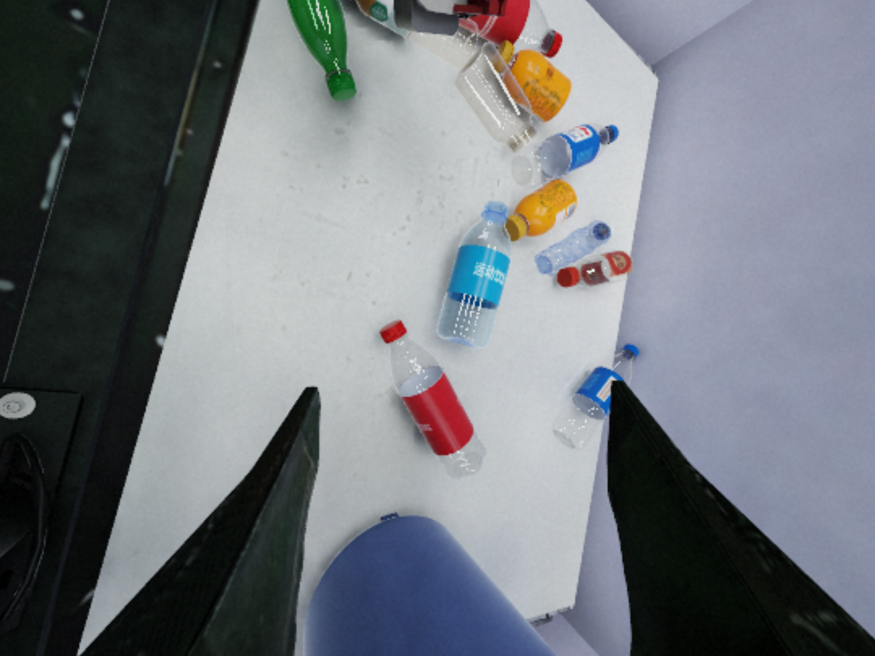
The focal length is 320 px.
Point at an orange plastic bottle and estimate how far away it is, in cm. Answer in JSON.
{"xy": [559, 193], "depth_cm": 47.1}
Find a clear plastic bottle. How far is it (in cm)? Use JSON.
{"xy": [592, 410], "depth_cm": 53.3}
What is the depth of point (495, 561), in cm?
51.7
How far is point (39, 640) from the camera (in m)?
0.277
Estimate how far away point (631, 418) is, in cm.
8.8
